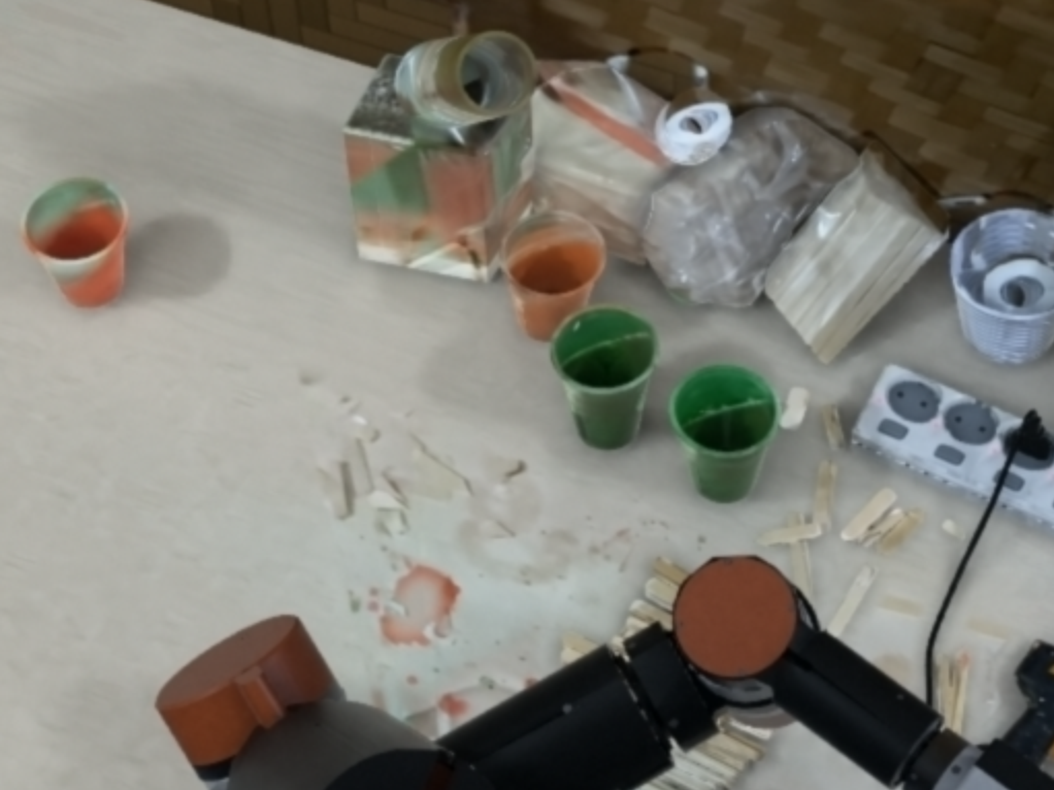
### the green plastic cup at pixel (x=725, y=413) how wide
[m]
Around 0.07 m.

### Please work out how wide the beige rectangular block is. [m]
Around 0.08 m.

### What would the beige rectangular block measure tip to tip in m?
Around 0.13 m.

